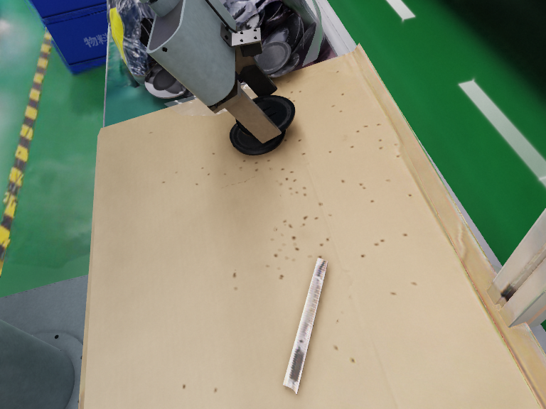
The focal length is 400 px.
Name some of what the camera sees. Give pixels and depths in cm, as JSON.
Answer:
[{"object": "thin white strip", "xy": [294, 366], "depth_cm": 38.5}]

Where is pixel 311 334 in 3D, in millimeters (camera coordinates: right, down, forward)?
(38, 129, 402)

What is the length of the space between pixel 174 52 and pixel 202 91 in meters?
0.050

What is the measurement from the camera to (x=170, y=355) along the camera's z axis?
0.416 meters

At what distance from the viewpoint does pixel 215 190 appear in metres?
0.540

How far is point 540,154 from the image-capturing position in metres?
0.533

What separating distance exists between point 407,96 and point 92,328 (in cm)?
54.2

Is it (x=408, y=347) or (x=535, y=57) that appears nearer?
(x=408, y=347)

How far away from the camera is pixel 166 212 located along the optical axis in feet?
1.737

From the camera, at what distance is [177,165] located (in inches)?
22.76

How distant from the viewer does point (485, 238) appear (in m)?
0.468

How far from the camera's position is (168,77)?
67.6cm

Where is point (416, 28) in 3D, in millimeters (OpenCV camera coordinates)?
(262, -321, 737)

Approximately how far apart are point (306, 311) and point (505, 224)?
263 mm

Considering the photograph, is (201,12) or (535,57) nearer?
(201,12)

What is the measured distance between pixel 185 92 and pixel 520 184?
1.677 feet

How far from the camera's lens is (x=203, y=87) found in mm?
419

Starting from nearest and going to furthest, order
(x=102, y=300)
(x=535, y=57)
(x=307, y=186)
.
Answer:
(x=102, y=300) < (x=307, y=186) < (x=535, y=57)
